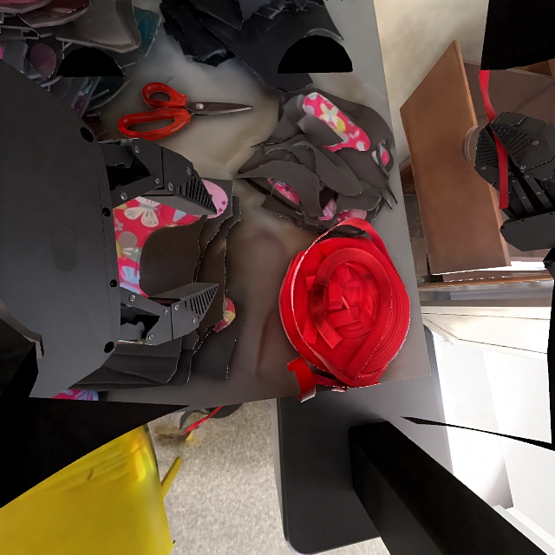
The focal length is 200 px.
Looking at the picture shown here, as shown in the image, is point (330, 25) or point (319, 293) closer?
point (319, 293)

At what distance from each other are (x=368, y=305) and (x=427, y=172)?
47.5 cm

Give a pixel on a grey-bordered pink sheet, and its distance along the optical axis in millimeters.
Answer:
(212, 222), 253 millimeters

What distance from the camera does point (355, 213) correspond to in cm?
31.6

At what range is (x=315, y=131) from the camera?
319 millimetres

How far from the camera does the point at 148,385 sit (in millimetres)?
230

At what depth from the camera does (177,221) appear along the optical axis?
0.798 feet

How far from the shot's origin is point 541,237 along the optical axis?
26.5cm

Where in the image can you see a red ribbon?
[351, 294]

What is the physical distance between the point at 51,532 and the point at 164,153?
2.631 ft

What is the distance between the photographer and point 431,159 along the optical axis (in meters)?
0.507

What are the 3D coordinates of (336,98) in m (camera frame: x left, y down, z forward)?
(-0.104, -0.314, 0.343)

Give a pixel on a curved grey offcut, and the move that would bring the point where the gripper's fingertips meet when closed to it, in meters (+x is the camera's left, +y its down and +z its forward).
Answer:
(303, 178), offset (-0.113, -0.125, 0.102)

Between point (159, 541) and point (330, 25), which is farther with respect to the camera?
point (159, 541)

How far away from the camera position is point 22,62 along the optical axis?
0.635 ft

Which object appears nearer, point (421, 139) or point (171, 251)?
point (171, 251)

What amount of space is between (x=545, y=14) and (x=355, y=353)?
301 mm

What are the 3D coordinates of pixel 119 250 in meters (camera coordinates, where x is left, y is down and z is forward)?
(0.185, -0.032, 0.228)

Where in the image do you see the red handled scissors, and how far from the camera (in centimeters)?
[167, 111], 28.7 centimeters

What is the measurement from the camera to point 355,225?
0.299 m

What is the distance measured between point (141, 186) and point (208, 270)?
159 mm
